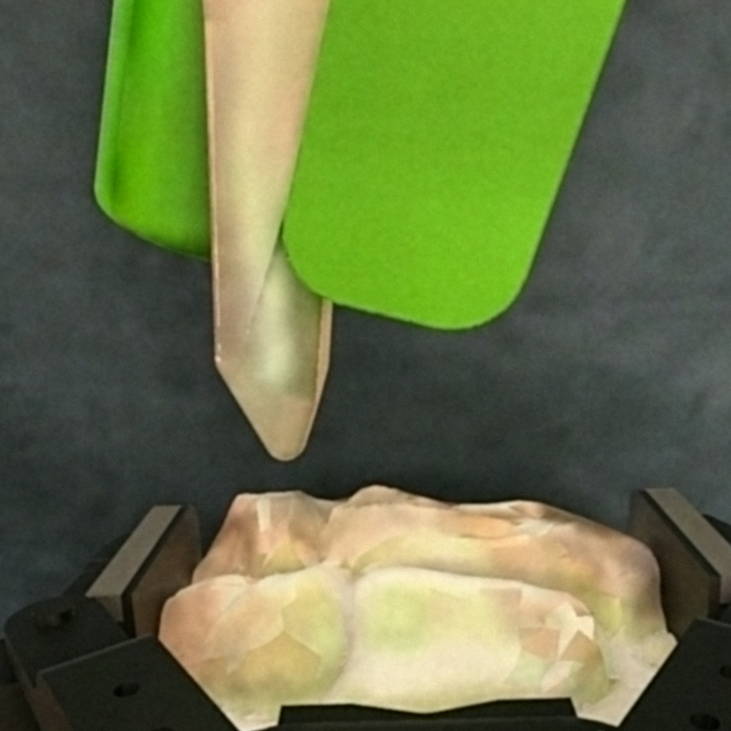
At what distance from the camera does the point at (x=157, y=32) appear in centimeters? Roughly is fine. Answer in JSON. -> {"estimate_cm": 11}
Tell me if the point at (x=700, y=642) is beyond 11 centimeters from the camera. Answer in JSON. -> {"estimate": false}
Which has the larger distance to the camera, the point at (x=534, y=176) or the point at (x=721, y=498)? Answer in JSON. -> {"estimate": "point at (x=721, y=498)"}
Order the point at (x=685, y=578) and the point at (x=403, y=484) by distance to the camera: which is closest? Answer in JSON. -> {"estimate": "point at (x=685, y=578)"}
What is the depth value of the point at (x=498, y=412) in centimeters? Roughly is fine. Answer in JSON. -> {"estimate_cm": 17}
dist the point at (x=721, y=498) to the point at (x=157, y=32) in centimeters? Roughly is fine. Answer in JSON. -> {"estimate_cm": 14}
